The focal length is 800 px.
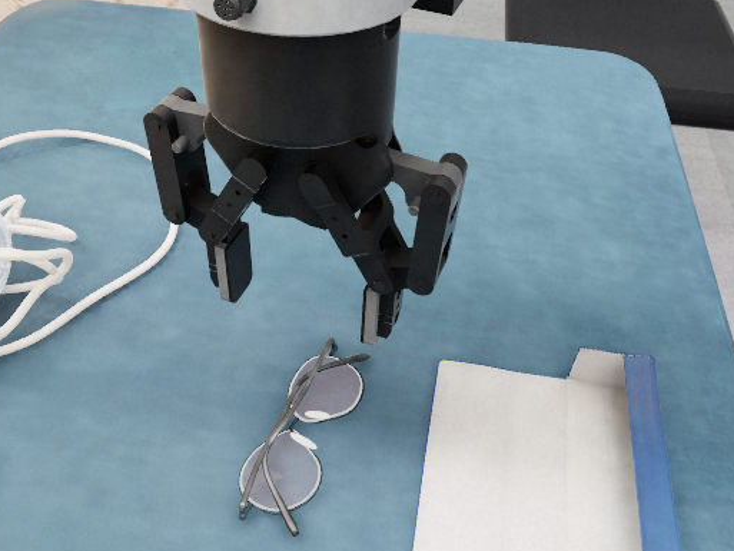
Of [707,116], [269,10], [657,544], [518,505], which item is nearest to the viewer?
[269,10]

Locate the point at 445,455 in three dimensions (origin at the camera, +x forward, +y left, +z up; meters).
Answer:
(0.484, -0.047, -0.108)

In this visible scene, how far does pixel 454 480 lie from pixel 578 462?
0.255ft

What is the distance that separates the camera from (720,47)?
1.509 m

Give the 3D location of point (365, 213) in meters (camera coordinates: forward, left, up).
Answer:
(0.354, 0.001, 0.027)

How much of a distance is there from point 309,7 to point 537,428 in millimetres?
335

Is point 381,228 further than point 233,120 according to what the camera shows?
Yes

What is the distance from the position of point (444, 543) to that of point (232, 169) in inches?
9.40

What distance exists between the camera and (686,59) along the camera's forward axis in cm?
146.9

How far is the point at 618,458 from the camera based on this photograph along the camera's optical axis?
48.8cm

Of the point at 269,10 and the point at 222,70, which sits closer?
the point at 269,10

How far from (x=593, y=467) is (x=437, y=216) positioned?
0.795ft

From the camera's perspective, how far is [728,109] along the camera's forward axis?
54.23 inches

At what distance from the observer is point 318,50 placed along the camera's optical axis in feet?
0.867

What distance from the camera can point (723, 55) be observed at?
148.8 centimetres

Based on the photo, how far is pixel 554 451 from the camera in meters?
0.490

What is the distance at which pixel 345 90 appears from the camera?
279 millimetres
